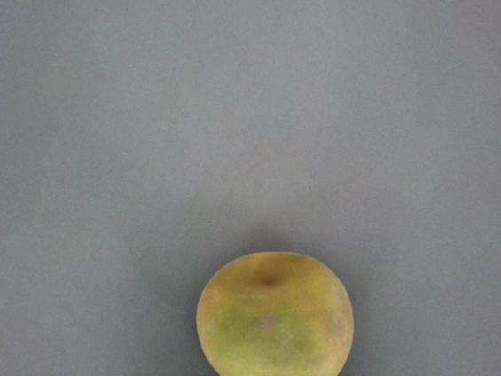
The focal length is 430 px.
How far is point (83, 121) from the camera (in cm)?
24.2
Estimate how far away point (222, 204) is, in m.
0.24
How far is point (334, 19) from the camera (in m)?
0.24
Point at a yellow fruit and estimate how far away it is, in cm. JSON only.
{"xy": [265, 318], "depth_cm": 17.1}
